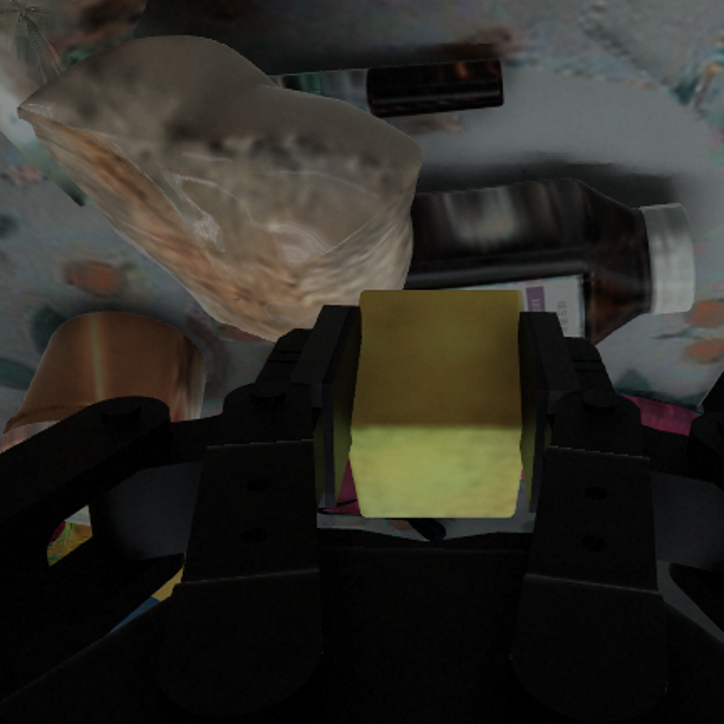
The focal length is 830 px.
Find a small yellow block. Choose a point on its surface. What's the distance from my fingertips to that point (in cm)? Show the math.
Where the fingertips would meet: at (438, 368), depth: about 15.8 cm
Small yellow block: at (453, 344), depth: about 16.2 cm
Forward = object depth - fingertip depth = 16.2 - 15.8 = 0.4 cm
Right of the fingertips: about 0.3 cm
Down from the fingertips: about -0.4 cm
Straight-line distance = sqrt(forward^2 + right^2 + down^2) = sqrt(0.4^2 + 0.3^2 + (-0.4)^2) = 0.6 cm
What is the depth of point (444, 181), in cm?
30.4
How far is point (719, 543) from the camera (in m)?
0.114
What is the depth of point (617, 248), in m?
0.284
